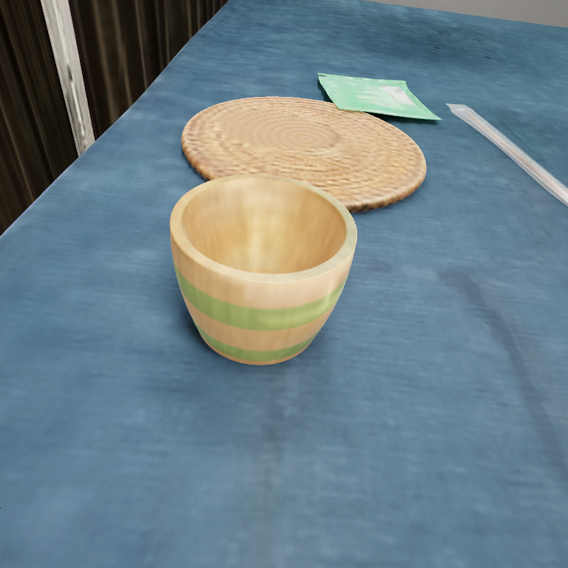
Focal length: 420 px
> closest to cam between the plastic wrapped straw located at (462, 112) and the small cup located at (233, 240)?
small cup
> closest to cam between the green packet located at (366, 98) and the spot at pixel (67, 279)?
spot at pixel (67, 279)
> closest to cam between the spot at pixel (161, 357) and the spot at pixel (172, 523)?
spot at pixel (172, 523)
